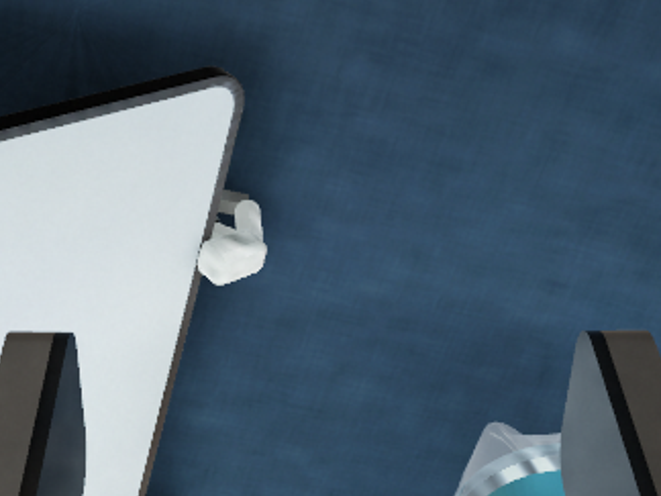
farther object (the spot at pixel 333,482 | the spot at pixel 266,9) ... The spot at pixel 333,482.
depth to the spot at pixel 143,60 ... 41cm.
the spot at pixel 345,250 depth (from camera) ... 45cm.
camera-to-spot at pixel 492,45 distance ... 41cm.
Euclidean the spot at pixel 143,60–the spot at pixel 266,9 ... 4cm.
distance between the spot at pixel 151,174 and the spot at pixel 492,45 ... 11cm.
the spot at pixel 151,174 range from camera ... 37cm.
